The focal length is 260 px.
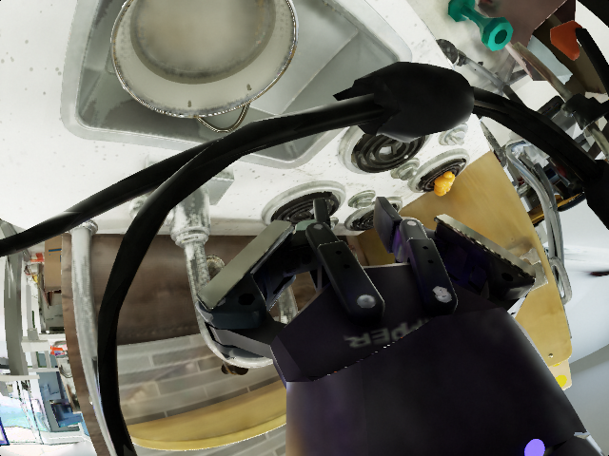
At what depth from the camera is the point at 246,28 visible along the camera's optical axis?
0.586 ft

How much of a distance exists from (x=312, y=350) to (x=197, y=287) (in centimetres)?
16.0

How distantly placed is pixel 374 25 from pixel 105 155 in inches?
9.51

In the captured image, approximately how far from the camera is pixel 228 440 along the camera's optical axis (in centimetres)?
14.1

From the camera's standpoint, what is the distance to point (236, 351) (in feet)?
0.28

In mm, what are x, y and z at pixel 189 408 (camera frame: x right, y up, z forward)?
(-129, -204, 226)

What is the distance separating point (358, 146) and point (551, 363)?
55.6cm

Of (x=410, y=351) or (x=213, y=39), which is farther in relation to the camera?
(x=213, y=39)

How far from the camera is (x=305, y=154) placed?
278 millimetres

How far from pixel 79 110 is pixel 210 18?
0.13m

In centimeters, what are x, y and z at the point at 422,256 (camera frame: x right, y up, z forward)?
(4.5, -1.1, 9.2)

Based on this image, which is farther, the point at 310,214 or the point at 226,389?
the point at 310,214

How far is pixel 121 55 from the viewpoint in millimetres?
121

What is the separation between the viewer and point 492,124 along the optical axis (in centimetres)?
143.9

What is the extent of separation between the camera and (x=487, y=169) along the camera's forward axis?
42.8 centimetres

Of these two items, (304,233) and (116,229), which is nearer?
(304,233)

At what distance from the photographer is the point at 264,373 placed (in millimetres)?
308
